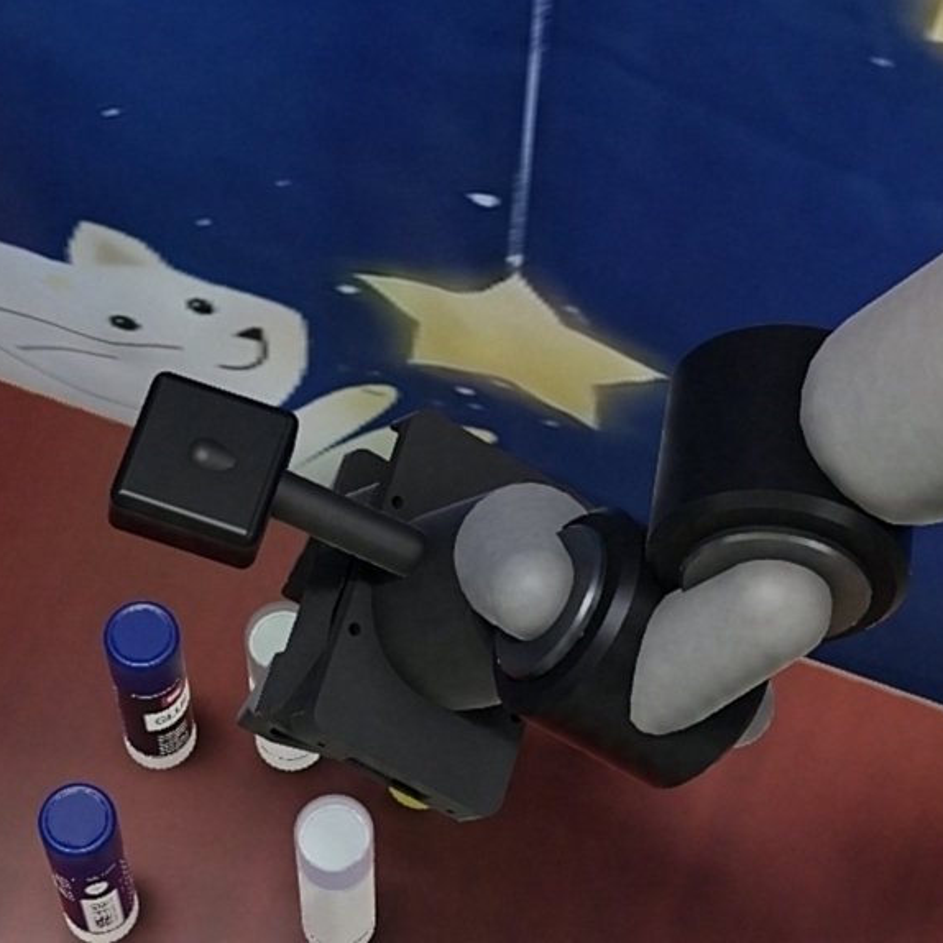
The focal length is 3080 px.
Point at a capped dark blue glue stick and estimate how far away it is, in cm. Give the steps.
Pixel: (94, 912)
Opposite edges: (62, 908), (134, 888)
Apparent size = √((134 - 62)² + (908 - 888)²) = 75 px
Real size ≈ 2.5 cm
Depth = focal length · real size / apparent size = 3080 · 2.5 / 75 = 102.7 cm
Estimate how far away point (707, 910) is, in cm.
106.9
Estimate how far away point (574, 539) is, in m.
0.77
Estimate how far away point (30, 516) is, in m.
1.13
